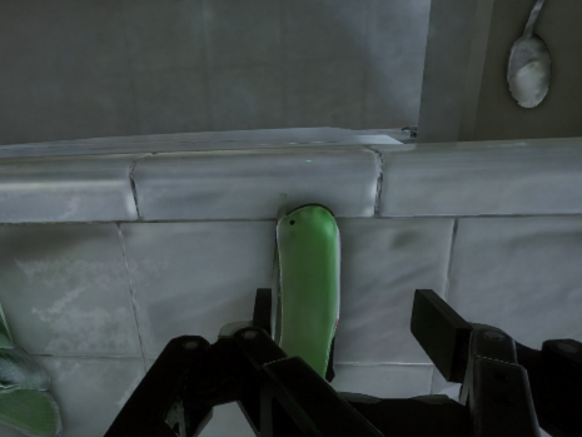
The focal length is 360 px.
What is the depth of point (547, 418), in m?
0.11
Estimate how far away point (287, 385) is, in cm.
8.8
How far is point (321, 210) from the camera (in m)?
0.21
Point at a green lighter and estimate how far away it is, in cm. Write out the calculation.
Location: (301, 316)
Edge pixels: (281, 293), (340, 293)
Span in pixels = 340 − 281 = 59 px
Real span ≈ 3.8 cm
Depth = focal length × real span ÷ span in pixels = 360 × 3.8 ÷ 59 = 23.2 cm
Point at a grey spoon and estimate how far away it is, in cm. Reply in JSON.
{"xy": [521, 60], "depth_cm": 34.2}
